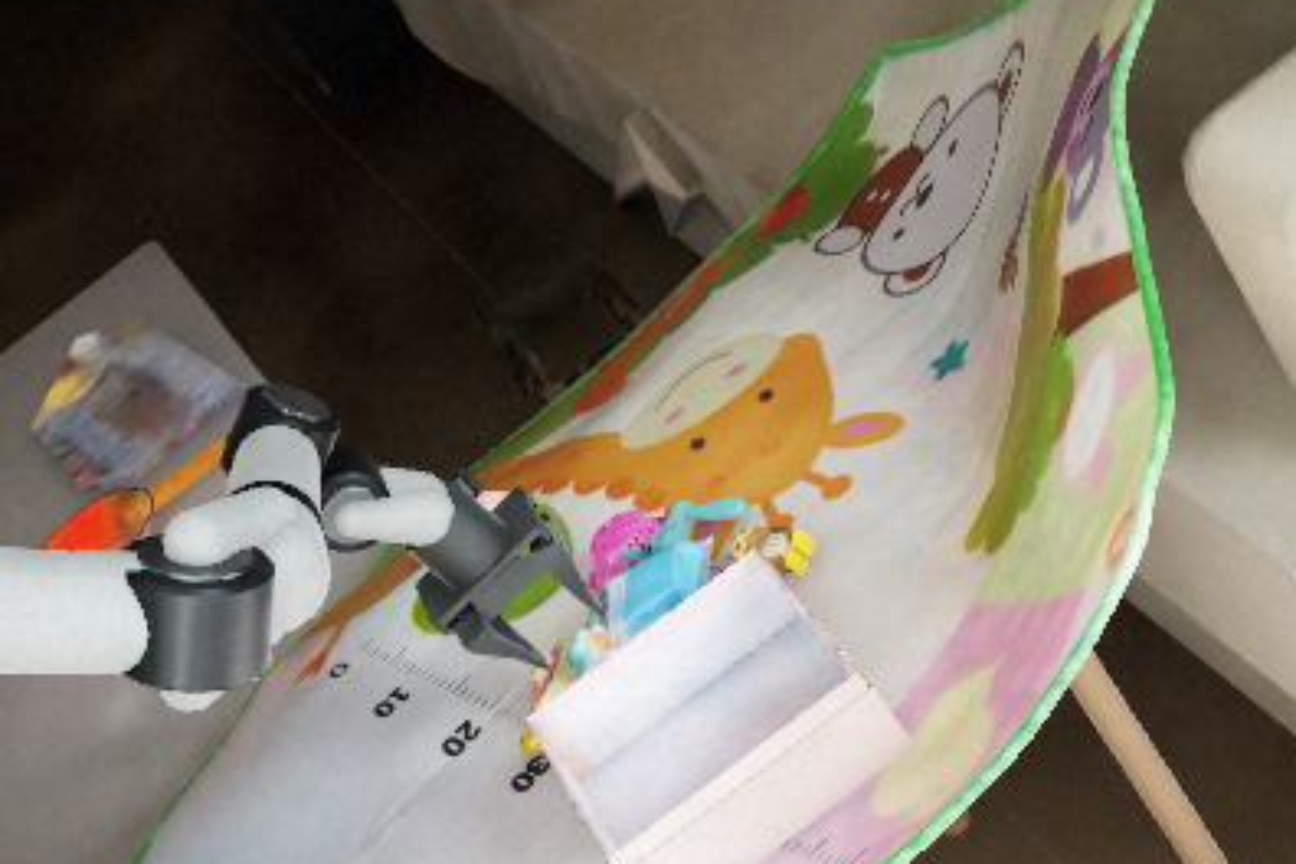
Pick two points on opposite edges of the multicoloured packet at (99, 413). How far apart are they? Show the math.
Physical span ≈ 18.6 cm
Endpoints: (52, 453), (182, 346)
Span in pixels = √((182 − 52)² + (453 − 346)²) = 168 px
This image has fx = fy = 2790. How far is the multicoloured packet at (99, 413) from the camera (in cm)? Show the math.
Depth = focal length × physical span ÷ span in pixels = 2790 × 18.6 ÷ 168 = 308.9 cm
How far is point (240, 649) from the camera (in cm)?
153.7
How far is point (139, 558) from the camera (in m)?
1.53
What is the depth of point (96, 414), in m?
3.11
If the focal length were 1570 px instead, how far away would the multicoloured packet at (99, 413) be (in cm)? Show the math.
Depth = focal length × physical span ÷ span in pixels = 1570 × 18.6 ÷ 168 = 173.8 cm
